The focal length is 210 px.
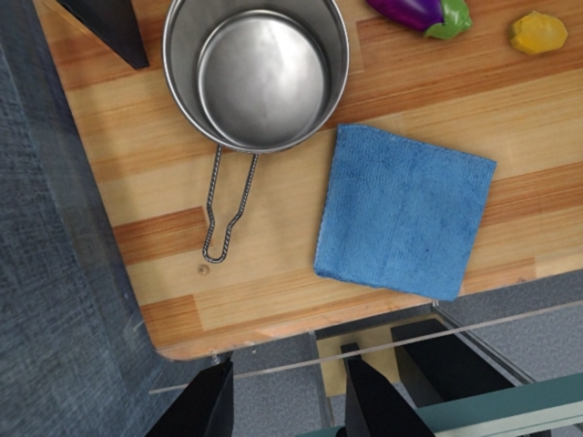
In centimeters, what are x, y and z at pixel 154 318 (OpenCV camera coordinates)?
(-10.3, 7.5, 15.5)

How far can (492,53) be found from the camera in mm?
135

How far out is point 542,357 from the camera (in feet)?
2.706

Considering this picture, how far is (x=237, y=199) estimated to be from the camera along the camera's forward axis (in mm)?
145

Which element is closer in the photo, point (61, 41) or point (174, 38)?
point (174, 38)

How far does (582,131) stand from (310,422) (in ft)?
3.788

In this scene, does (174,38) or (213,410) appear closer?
(213,410)

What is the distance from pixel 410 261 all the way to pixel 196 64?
194 mm

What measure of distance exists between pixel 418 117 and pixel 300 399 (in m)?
1.065

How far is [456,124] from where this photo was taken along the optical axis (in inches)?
5.52

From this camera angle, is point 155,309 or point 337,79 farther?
point 155,309

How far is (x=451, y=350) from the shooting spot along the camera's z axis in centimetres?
57.2

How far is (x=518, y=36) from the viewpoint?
0.130 meters

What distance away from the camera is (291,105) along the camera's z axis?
136 millimetres

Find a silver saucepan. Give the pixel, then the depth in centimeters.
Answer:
(240, 55), 13.3 centimeters

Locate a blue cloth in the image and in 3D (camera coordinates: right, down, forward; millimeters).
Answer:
(381, 228), at (62, 7, 142)

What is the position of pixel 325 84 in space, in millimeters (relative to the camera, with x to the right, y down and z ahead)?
(22, -88, 135)

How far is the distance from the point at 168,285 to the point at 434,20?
0.246 metres

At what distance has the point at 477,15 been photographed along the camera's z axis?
132 millimetres
